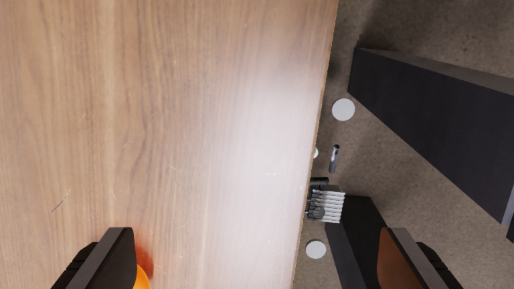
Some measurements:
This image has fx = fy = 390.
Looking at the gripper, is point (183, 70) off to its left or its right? Looks like left.
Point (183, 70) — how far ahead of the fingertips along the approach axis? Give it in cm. Around 27.5 centimetres forward.
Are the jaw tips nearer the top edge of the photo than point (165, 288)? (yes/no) Yes.
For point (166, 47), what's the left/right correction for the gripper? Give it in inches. From here, 3.5 inches left.
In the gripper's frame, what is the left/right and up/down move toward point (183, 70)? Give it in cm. Move 7.4 centimetres left and 2.9 centimetres up.
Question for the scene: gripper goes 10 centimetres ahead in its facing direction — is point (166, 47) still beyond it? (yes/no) yes
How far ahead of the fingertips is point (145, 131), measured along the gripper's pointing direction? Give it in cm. Something like 27.6 centimetres.
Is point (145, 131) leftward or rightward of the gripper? Left, as far as I can tell.
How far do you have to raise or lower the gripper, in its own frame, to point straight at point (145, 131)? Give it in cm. The gripper should go 3.5 centimetres down.
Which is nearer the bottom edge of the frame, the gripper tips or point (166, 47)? The gripper tips are closer to the bottom edge than point (166, 47).
